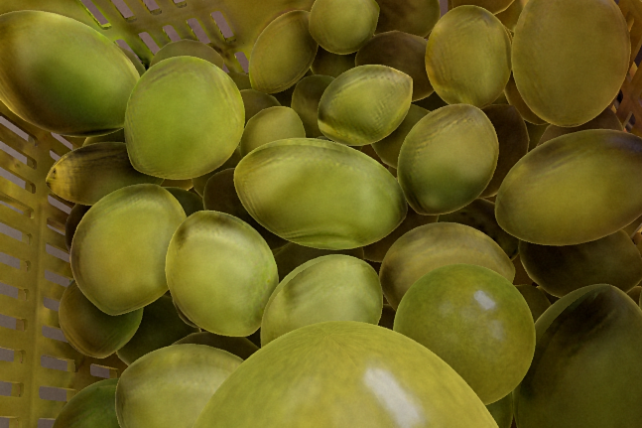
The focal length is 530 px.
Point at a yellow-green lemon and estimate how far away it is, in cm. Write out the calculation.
Position in the image: (122, 276)
Endpoints: (108, 313), (140, 183)
Size in the image = sqrt((140 - 108)**2 + (313 - 183)**2) = 134 px
True size ~ 6.4 cm
Distance = focal length * true size / size in the image = 530 * 6.4 / 134 = 25.3 cm
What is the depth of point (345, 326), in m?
0.07
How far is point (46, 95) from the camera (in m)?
0.26
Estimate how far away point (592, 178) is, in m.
0.23
